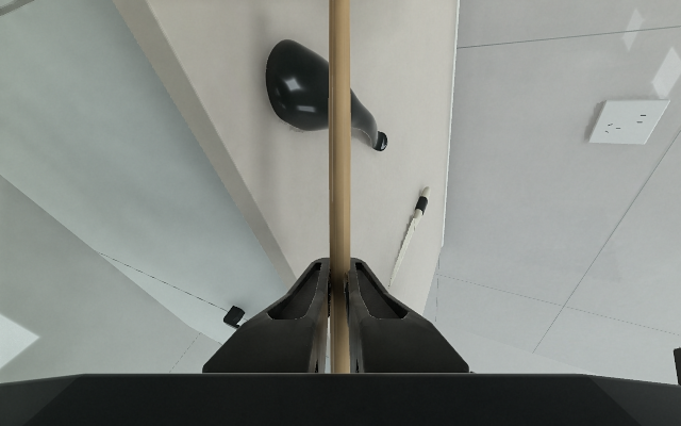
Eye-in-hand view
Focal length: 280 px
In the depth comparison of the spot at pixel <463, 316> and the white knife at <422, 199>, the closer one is the white knife at <422, 199>.
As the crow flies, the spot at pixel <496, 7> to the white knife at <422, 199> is 36.9 cm.
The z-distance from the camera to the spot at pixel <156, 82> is 13.6 cm.
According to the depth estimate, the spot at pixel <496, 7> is 49.3 cm from the camera.
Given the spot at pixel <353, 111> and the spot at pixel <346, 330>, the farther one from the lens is the spot at pixel <353, 111>.
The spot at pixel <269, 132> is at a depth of 14.0 cm.
